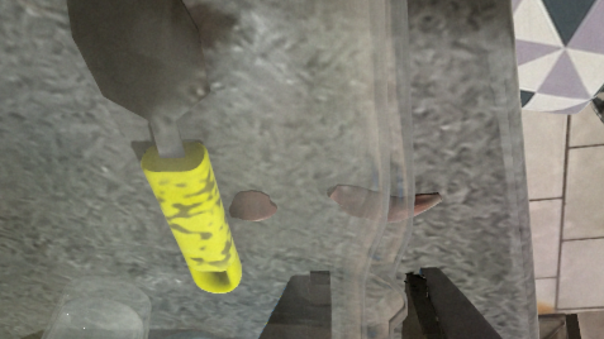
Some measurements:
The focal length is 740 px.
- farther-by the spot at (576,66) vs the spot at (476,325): 58.9 cm.
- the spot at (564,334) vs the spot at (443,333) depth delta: 185.9 cm.
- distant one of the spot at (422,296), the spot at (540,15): The spot at (540,15).
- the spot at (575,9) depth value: 61.9 cm.
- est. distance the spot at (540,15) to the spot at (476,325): 59.4 cm.
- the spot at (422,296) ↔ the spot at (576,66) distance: 63.5 cm.
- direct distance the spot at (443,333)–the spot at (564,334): 201.9 cm.
